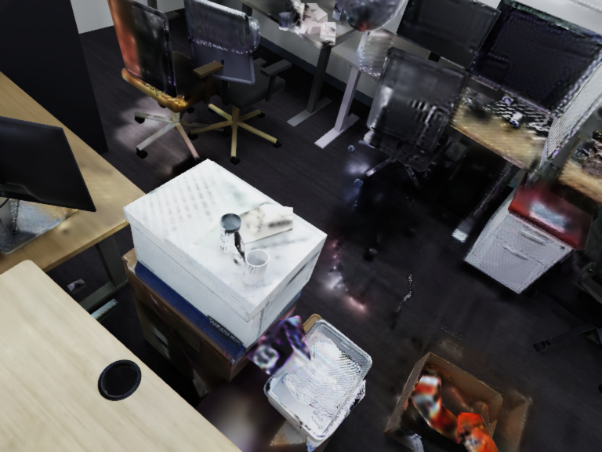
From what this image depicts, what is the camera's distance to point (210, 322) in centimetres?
112.7

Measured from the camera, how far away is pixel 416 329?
209.5 centimetres

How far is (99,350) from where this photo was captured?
918 mm

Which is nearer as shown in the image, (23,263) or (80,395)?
(80,395)

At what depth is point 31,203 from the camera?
4.116 ft

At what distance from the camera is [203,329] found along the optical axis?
1.132 m

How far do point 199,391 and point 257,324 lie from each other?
2.577 feet

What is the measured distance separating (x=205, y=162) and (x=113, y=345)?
0.615m

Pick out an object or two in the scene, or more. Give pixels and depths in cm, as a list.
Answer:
- white mug [252, 273]: 92.1 cm
- white cup [227, 232]: 94.8 cm
- off-white rectangular slab [265, 217]: 111.0 cm

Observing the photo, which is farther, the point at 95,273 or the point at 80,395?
the point at 95,273

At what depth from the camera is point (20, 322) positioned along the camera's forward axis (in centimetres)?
92.7

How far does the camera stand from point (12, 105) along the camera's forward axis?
1557mm

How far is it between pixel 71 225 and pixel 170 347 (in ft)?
2.127

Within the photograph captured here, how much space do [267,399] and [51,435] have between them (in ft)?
2.301

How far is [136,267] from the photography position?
1218 mm

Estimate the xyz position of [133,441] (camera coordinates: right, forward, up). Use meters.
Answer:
(-0.363, 0.814, -0.467)

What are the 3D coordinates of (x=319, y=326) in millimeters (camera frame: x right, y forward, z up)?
(68, 1392, -371)

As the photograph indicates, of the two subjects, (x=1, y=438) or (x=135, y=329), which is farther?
(x=135, y=329)
